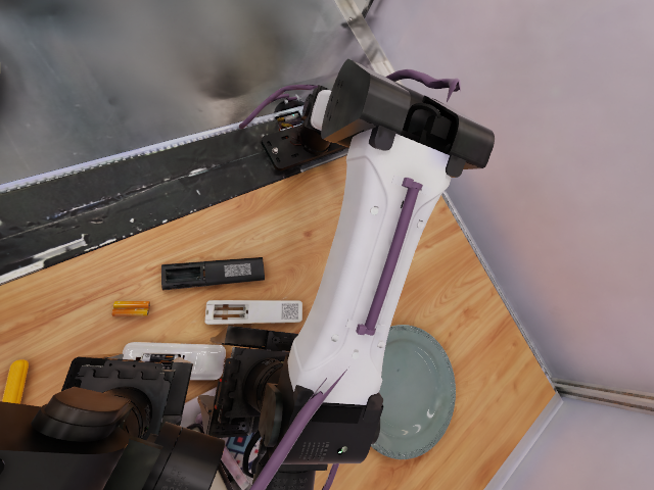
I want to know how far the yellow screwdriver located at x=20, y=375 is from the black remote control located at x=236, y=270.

28 cm

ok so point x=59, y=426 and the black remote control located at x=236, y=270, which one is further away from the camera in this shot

the black remote control located at x=236, y=270

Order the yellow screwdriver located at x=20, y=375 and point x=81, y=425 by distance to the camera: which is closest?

point x=81, y=425

